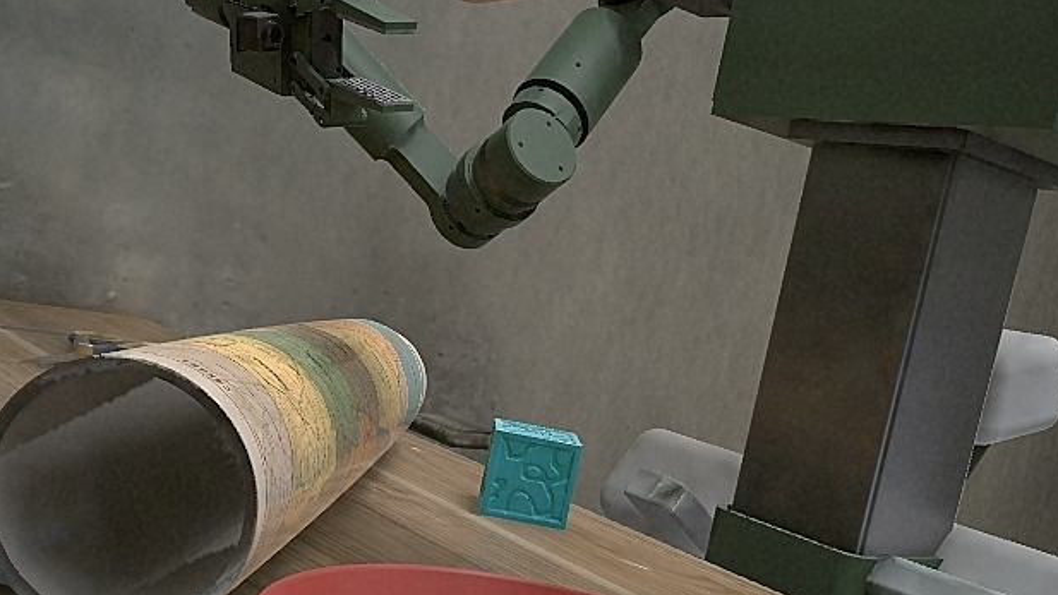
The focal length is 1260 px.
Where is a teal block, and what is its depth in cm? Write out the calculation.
Location: (546, 456)
Opposite edges: (485, 465), (574, 483)
Apparent size = √((574 - 485)² + (483 - 465)²) = 91 px
True size ≈ 5.2 cm
Distance from the camera = focal length · true size / apparent size = 1260 · 5.2 / 91 = 72.0 cm
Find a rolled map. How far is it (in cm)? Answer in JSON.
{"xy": [192, 503], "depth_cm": 57.6}
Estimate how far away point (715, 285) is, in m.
1.912
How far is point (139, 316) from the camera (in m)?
1.397
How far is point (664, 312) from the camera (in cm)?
186.2
